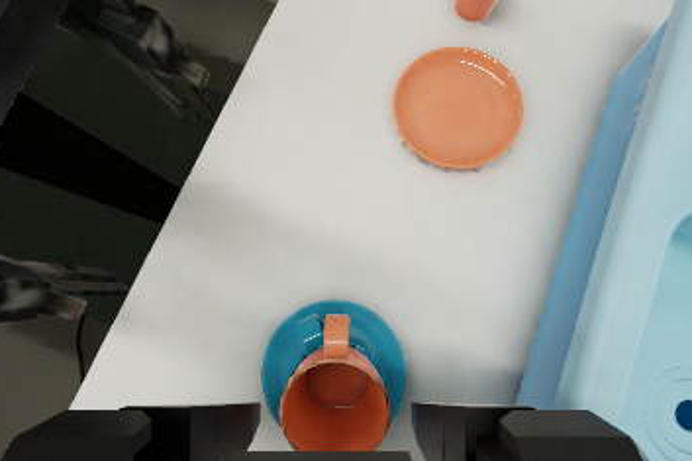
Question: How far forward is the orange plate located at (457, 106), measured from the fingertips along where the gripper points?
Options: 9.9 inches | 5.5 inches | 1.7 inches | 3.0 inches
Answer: 3.0 inches

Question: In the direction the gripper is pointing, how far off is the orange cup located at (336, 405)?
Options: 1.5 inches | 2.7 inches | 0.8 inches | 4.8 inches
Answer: 1.5 inches

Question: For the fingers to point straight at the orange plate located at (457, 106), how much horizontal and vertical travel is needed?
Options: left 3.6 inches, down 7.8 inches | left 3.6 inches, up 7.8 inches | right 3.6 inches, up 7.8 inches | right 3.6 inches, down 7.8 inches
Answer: right 3.6 inches, up 7.8 inches

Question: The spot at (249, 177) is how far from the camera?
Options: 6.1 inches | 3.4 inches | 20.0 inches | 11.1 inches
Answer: 11.1 inches

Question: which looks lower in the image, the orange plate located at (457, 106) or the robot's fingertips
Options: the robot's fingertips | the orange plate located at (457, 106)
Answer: the robot's fingertips

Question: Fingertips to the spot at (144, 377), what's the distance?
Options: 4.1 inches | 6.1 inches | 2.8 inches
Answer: 6.1 inches

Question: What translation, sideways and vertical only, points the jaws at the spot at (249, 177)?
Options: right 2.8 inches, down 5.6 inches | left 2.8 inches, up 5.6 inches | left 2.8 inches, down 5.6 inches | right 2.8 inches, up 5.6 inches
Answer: left 2.8 inches, up 5.6 inches

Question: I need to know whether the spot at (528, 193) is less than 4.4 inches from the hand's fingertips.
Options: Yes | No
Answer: No

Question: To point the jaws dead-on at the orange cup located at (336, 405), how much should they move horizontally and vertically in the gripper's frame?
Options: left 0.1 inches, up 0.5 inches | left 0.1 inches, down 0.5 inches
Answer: left 0.1 inches, down 0.5 inches

